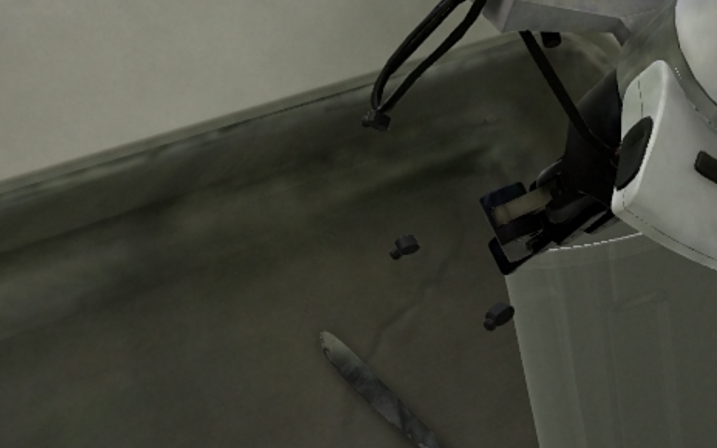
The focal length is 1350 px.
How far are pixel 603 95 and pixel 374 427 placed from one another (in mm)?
335

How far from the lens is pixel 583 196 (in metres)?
0.657

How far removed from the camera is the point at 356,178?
0.938 metres

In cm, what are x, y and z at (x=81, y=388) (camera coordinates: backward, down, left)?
(-79.5, 9.7, 16.4)

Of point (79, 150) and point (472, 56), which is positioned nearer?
point (79, 150)

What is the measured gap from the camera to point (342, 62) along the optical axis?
0.799m

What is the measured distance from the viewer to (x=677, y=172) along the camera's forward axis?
56.2 cm

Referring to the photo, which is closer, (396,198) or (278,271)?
(278,271)

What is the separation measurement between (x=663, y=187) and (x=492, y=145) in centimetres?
44.9

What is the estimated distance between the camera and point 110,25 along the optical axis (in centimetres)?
73.0

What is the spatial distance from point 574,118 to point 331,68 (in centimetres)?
21.5

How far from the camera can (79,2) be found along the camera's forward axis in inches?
28.59

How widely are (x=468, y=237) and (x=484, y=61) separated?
5.69 inches

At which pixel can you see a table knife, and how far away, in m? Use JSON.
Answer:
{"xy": [383, 399], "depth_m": 0.890}

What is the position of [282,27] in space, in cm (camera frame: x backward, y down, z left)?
(-78.7, -11.5, 4.5)

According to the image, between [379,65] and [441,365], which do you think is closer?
[379,65]

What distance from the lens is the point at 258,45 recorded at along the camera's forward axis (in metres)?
0.774

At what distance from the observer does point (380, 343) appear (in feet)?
2.978
